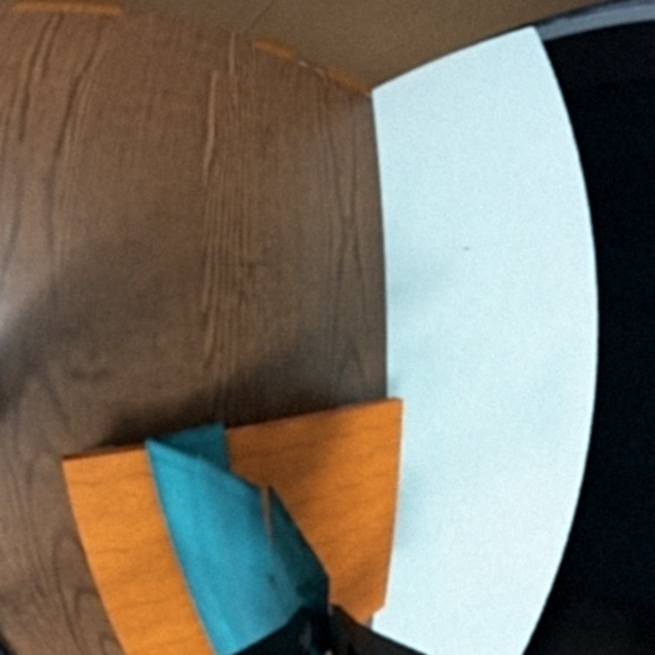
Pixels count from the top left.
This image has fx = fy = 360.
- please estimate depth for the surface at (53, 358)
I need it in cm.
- The depth is 31.0 cm.
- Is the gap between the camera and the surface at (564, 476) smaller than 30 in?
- yes
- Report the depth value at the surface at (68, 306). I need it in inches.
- Approximately 12.7 in.
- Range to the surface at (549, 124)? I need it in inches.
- The surface at (549, 124) sits about 15.9 in away.
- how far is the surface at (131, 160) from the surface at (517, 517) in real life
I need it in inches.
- approx 29.3 in
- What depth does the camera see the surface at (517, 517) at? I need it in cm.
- That's 45.3 cm.
